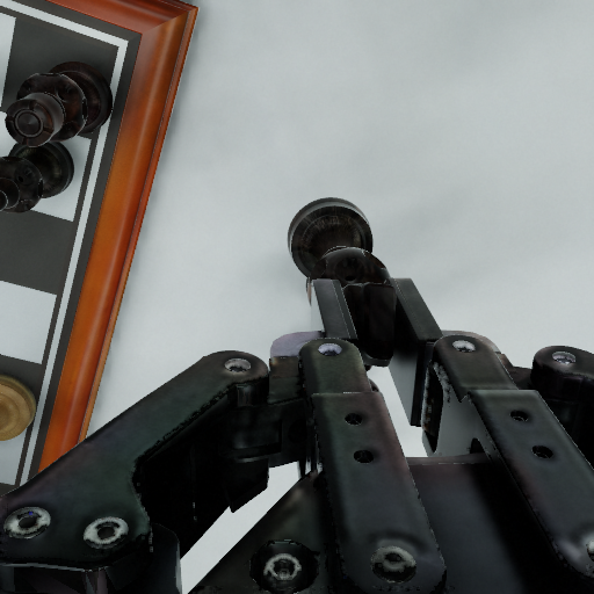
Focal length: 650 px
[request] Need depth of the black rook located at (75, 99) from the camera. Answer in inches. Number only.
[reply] 9.1
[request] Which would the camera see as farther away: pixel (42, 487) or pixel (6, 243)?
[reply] pixel (6, 243)
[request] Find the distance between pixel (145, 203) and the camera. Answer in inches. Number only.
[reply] 12.1
